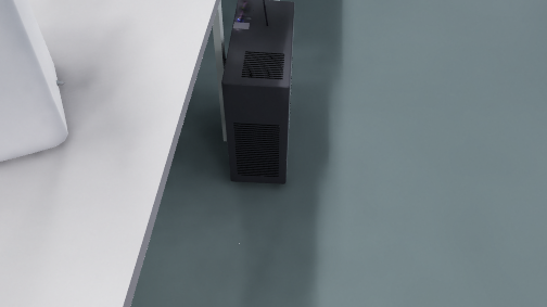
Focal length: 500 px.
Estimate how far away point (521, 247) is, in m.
1.547
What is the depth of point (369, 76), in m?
2.038
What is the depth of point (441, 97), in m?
1.988
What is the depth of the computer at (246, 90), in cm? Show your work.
Real span ≈ 17.9 cm
Edge pixels: (222, 89), (290, 92)
Span in the image = sqrt((290 - 222)^2 + (92 - 89)^2) = 68 px
Distance from the camera = focal length * real span / span in the image = 500 * 17.9 / 68 = 131.6 cm
